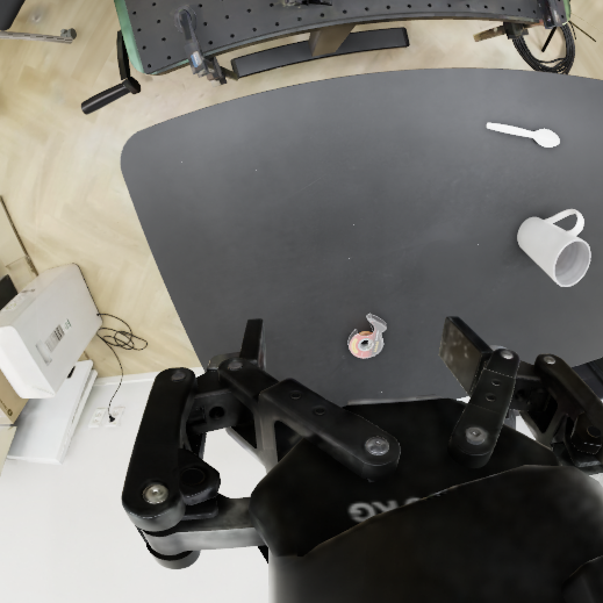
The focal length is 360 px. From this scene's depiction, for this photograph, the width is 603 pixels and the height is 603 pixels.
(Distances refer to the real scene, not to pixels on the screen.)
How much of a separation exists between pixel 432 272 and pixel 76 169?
4.403 feet

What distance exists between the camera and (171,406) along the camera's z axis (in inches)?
3.68

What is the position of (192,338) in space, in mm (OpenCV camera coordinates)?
(-210, 70, 661)

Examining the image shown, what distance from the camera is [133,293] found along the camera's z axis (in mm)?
1453

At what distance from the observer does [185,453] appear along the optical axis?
77 millimetres

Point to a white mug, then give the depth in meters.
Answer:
(544, 248), 0.476 meters

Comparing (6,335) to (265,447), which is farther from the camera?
(6,335)

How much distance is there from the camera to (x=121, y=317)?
1.516 m

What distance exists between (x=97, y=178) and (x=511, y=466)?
58.99 inches

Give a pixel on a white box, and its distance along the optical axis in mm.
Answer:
(60, 320), 1204 mm

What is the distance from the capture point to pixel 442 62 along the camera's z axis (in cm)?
100.3

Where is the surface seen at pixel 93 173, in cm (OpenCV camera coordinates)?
(-81.0, -51.0, 117.3)

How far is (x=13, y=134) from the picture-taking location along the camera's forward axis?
103.7cm

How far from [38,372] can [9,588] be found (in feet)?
2.894

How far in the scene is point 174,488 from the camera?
6.7 centimetres

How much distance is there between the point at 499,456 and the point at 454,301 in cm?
60.7

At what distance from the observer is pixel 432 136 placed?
1.575ft

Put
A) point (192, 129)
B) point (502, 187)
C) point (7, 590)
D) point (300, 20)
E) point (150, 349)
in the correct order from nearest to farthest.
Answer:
point (300, 20), point (192, 129), point (502, 187), point (7, 590), point (150, 349)

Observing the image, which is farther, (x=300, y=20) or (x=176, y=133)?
(x=176, y=133)
